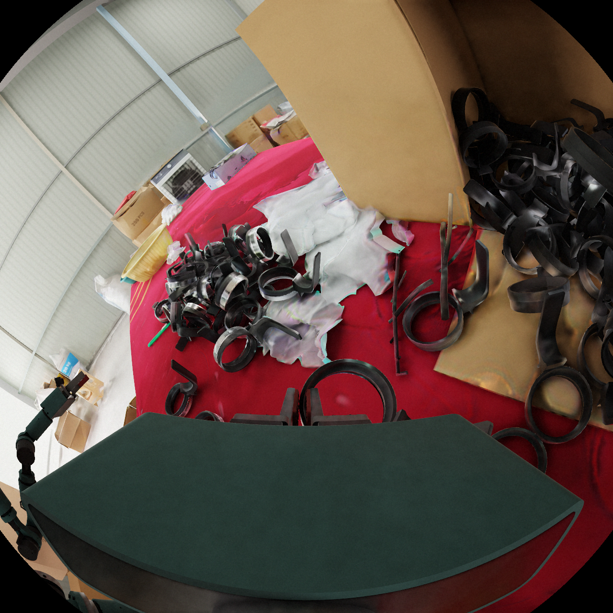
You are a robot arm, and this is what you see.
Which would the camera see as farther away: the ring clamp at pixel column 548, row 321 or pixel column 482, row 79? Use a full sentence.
In terms of distance to the camera, between the ring clamp at pixel column 548, row 321 and pixel column 482, row 79 the larger belongs to pixel column 482, row 79.
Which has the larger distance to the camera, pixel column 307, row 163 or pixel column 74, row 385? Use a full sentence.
From the camera's viewpoint, the farther of pixel column 307, row 163 and pixel column 74, row 385 is pixel column 307, row 163.
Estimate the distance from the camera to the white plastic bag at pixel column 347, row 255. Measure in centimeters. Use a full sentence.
The camera sees the white plastic bag at pixel column 347, row 255 at a depth of 39.1 cm.
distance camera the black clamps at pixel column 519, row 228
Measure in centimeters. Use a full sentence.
The black clamps at pixel column 519, row 228 are at a depth of 22.9 cm.
